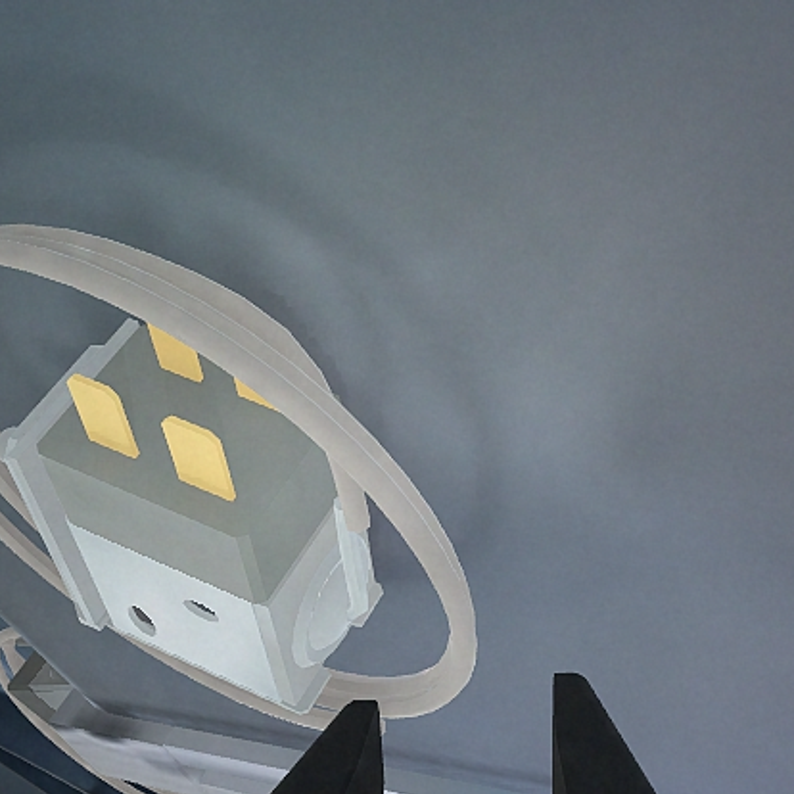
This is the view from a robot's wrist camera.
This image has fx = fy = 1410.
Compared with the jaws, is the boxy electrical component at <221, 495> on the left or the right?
The boxy electrical component at <221, 495> is positioned to the gripper's left.

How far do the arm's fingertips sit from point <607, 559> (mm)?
The Euclidean distance from the gripper fingertips to point <607, 559> is 30mm.

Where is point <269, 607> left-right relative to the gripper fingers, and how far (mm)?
The off-center distance of point <269, 607> from the gripper centerline is 24mm to the left.

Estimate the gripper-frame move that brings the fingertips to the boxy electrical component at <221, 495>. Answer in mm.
The hand-frame displacement from the fingertips to the boxy electrical component at <221, 495> is 28mm to the left, 17mm up and 19mm forward.

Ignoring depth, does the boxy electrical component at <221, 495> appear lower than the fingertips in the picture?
No.

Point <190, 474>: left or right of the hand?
To grasp point <190, 474>, the jaws have to slide left.

